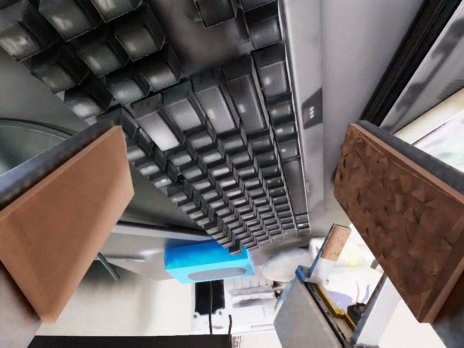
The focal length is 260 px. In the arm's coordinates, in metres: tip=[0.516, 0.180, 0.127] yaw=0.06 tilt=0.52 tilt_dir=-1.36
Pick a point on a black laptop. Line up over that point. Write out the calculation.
Black laptop: pixel (405, 59)
Where the gripper would land: (218, 24)
Gap right in the picture ≈ 0.120 m
Gap up in the picture ≈ -0.028 m
Picture right, in the arm's axes = (cos(yaw), sin(yaw)) = (cos(0.06), sin(0.06)) = (0.998, 0.060)
Picture up, in the arm's axes = (-sin(yaw), cos(yaw)) = (-0.060, 0.998)
Move = gap right · picture right + gap up · picture up = 0.120 · (0.998, 0.060) + (-0.028) · (-0.060, 0.998) = (0.121, -0.021) m
Target = tip + move = (0.516, 0.180) + (0.121, -0.021) = (0.637, 0.159) m
Length of the move = √(0.121² + (-0.021)²) = 0.123 m
Lined up before moving (within 0.02 m)? 0.123 ≥ 0.02, so no
